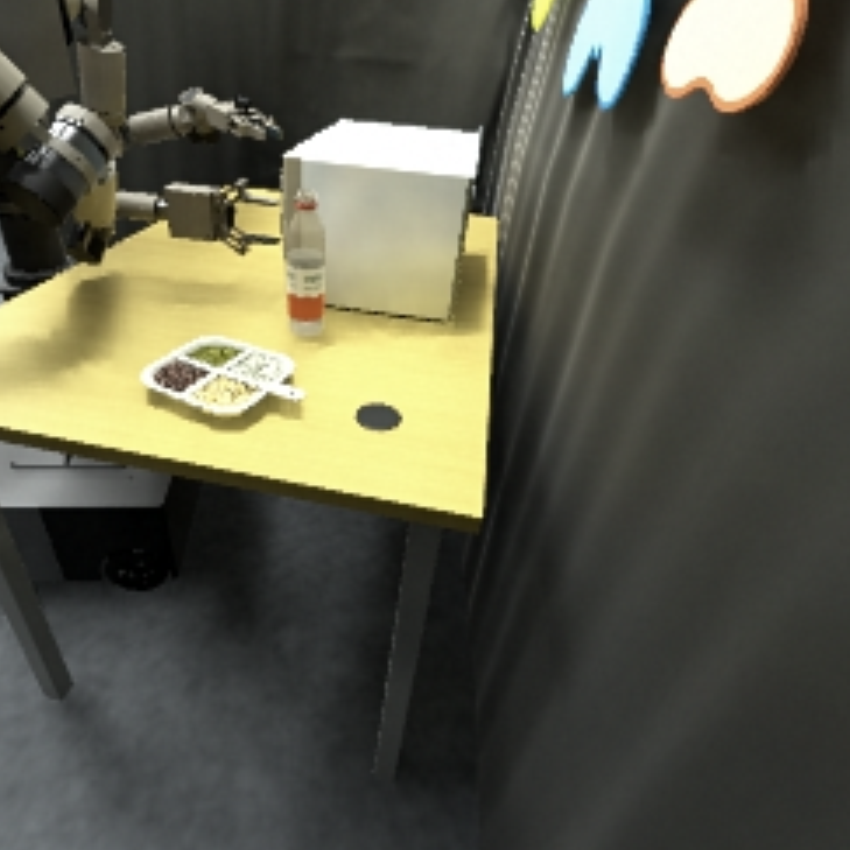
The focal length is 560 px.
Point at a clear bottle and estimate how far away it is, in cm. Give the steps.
Location: (299, 281)
Opposite edges: (306, 193), (306, 334)
Size in the image = 334 − 193 = 141 px
Actual size ≈ 21.0 cm
Depth = focal length × actual size / size in the image = 560 × 21.0 / 141 = 83.4 cm
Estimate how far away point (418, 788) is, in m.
1.046
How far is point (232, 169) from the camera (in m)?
2.012
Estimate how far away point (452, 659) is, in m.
1.267
